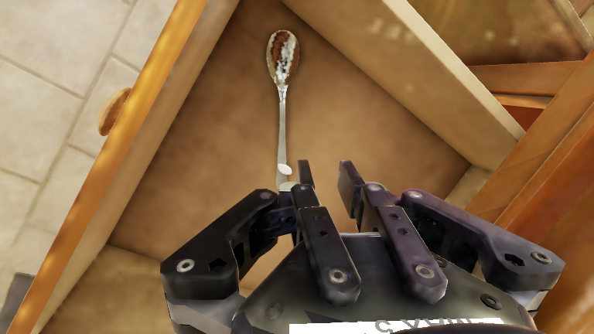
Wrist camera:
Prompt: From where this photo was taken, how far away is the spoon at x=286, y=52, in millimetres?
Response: approximately 261 mm

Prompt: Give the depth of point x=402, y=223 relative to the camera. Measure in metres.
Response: approximately 0.094 m

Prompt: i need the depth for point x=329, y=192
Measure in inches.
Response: approximately 13.2 in

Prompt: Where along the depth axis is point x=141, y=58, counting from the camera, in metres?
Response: approximately 0.760 m

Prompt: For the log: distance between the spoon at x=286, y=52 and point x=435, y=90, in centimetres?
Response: approximately 14.7 cm

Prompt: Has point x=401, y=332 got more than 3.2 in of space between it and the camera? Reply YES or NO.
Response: NO

